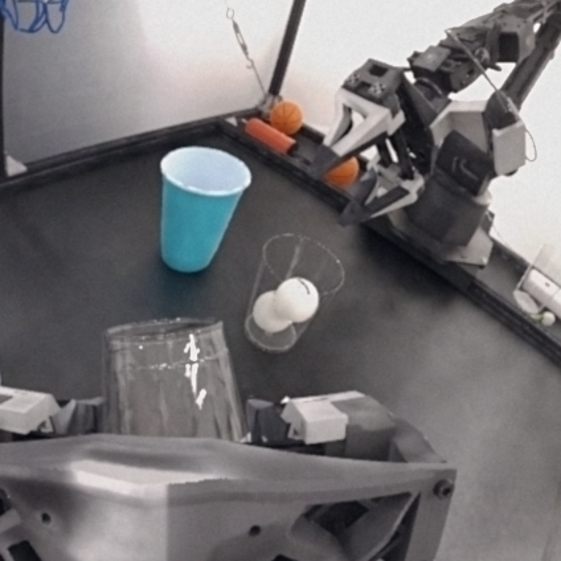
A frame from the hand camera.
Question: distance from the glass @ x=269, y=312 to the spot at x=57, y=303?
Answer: around 199 mm

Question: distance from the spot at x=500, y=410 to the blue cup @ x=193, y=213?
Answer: around 417 mm

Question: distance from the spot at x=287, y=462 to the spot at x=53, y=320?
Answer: around 329 mm

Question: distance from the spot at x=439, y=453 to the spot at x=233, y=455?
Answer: around 368 mm

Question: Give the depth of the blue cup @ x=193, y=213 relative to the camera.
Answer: around 375 mm

